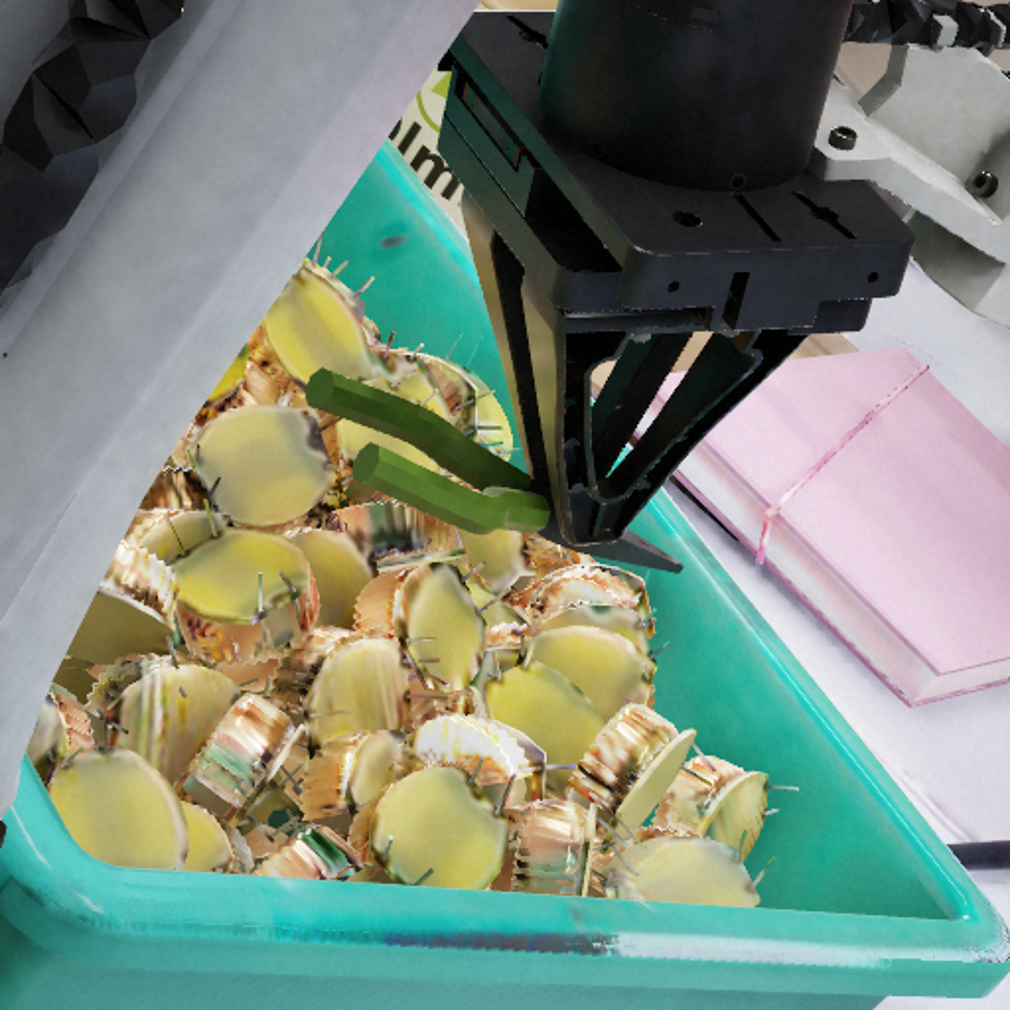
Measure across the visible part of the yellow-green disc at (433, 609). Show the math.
True size ≈ 3.0 cm
Edge pixels: (398, 568), (481, 665)
Apparent size = √((481 − 398)² + (665 − 568)²) = 128 px
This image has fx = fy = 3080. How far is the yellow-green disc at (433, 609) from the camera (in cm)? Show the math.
Depth = focal length × true size / apparent size = 3080 × 3.0 / 128 = 72.2 cm
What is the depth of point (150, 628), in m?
0.644
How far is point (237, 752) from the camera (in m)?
0.634
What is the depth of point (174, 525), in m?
0.672
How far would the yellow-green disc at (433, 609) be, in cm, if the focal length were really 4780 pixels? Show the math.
Depth = focal length × true size / apparent size = 4780 × 3.0 / 128 = 112.0 cm
